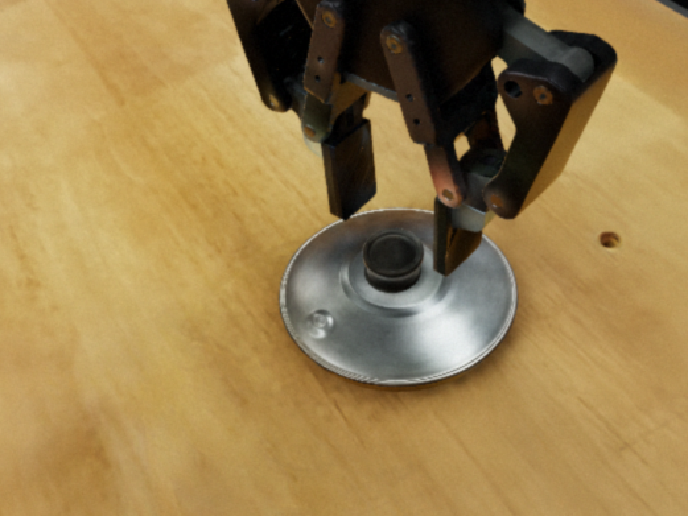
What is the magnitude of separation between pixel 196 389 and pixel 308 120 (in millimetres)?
114

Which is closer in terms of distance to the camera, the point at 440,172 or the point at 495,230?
the point at 440,172

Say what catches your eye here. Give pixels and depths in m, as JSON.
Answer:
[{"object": "silver lid", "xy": [346, 297], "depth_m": 0.369}]

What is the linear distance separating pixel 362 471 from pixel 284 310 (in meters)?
0.07

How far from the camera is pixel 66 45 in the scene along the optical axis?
545mm

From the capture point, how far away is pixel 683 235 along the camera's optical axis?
0.40 m

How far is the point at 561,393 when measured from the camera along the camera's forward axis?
1.157ft

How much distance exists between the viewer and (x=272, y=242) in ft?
1.37

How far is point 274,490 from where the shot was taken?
33.2 centimetres

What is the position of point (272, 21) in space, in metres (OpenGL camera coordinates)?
(-0.026, 0.087, -0.336)

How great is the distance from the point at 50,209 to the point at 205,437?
6.24 inches

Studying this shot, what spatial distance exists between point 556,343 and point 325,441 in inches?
3.85

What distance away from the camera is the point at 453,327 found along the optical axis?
1.178ft

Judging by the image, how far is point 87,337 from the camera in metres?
0.39

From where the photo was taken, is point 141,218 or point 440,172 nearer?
point 440,172

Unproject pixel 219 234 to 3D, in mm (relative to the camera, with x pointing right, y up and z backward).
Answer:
(-57, 11, -423)

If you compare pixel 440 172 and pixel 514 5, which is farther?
pixel 440 172

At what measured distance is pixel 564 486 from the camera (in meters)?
0.33
